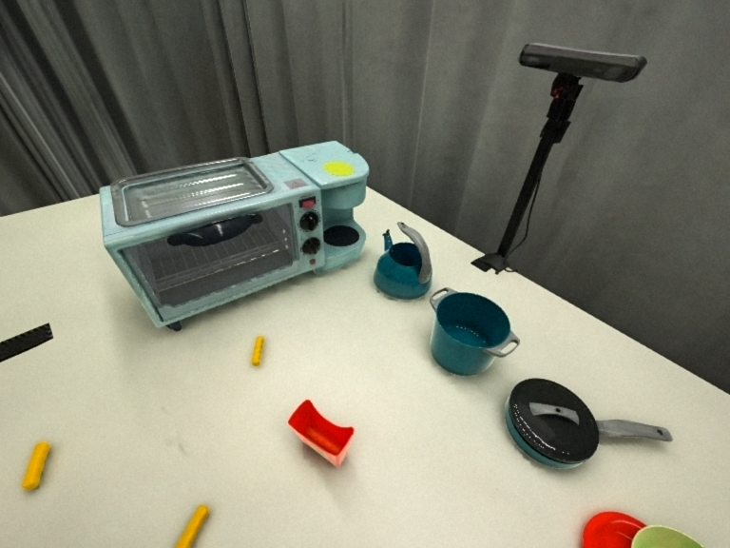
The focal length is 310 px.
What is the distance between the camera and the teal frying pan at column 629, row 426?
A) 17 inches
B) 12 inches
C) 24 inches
A
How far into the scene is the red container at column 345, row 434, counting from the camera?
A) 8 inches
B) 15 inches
B
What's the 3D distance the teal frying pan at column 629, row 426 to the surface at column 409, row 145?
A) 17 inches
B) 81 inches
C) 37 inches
C
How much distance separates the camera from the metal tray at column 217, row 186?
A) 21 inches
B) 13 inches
A
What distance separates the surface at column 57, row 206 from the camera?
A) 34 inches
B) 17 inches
A
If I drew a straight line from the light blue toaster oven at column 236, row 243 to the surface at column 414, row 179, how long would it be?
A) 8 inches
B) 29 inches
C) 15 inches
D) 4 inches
B
